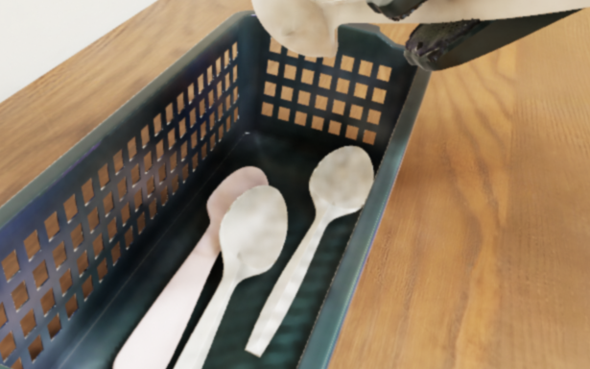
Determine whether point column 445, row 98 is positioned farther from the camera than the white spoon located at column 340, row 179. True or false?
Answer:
True
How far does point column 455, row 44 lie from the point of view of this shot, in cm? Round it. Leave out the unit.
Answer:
13
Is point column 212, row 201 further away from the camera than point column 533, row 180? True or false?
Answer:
False
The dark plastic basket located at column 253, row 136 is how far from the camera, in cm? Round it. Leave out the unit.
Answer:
43
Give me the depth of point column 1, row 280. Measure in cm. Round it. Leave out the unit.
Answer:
22
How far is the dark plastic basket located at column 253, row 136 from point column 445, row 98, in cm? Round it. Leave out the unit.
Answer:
18
